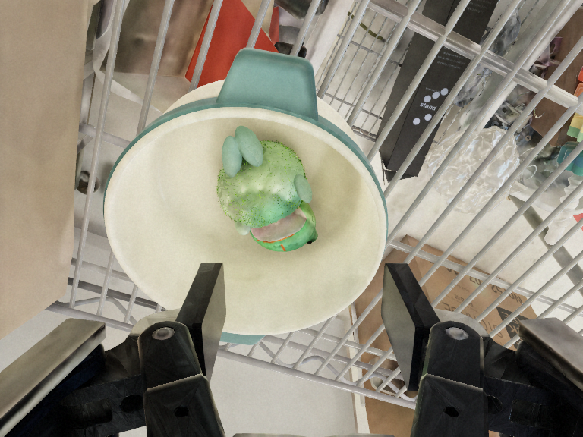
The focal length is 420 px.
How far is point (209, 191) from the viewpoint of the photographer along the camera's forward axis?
0.238m

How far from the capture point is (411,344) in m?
0.109

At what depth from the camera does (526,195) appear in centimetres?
78.8

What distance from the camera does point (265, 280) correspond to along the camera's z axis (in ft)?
0.821

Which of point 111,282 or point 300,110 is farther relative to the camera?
point 111,282

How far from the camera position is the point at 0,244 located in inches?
8.48

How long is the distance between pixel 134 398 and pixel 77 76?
0.163 meters

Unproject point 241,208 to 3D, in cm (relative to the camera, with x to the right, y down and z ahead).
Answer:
(-2.5, -0.5, 20.7)

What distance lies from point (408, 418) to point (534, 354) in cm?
93.0

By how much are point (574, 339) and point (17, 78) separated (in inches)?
8.37

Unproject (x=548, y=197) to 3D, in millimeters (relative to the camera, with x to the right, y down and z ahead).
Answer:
(507, -41, 821)

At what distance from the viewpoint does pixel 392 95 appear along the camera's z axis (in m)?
0.785

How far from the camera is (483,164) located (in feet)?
0.755

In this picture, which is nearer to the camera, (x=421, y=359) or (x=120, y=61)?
(x=421, y=359)

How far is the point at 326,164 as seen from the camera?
22.7 cm

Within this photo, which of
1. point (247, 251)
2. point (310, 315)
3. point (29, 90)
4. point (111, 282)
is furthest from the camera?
point (111, 282)

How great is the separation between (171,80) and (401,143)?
0.491 metres
